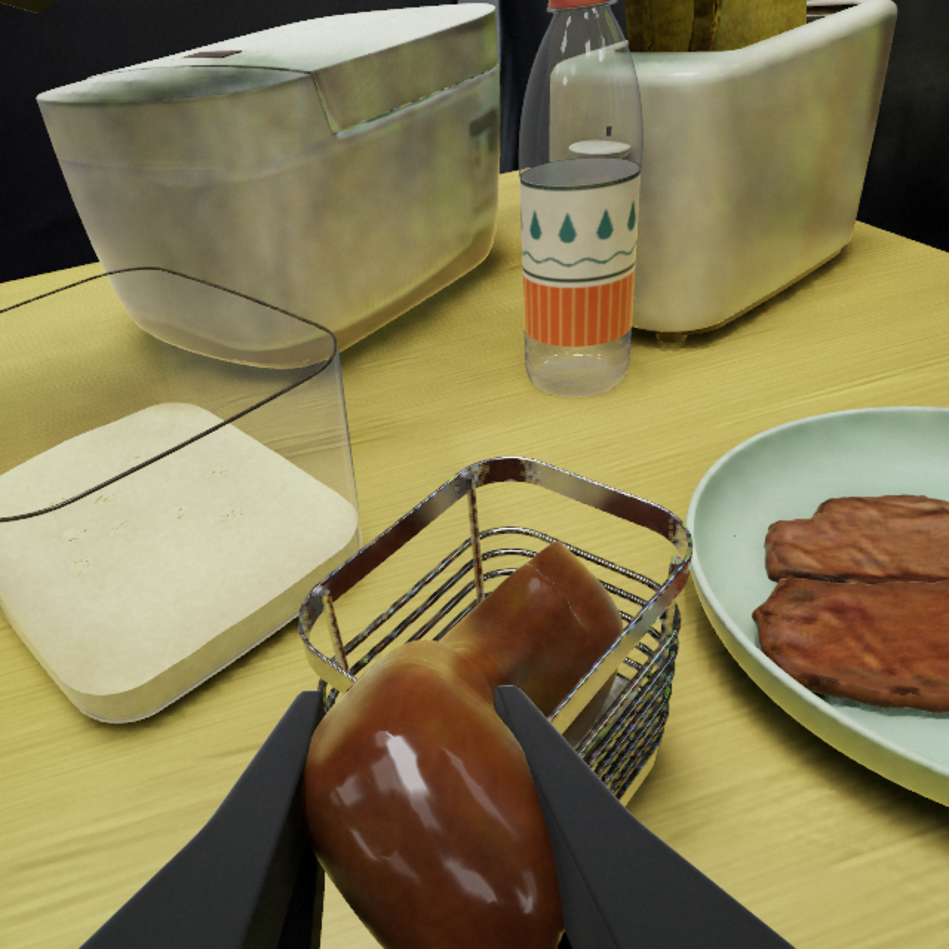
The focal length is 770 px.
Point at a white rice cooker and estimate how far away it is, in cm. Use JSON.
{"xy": [335, 166], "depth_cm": 46.4}
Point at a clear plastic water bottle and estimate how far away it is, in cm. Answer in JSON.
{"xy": [567, 82], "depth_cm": 37.1}
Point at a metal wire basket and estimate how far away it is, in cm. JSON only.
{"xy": [623, 759], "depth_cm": 22.3}
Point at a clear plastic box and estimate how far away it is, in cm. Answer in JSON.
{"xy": [208, 521], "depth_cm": 28.1}
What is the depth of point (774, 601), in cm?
29.2
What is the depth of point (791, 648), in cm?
27.6
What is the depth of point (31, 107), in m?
1.000
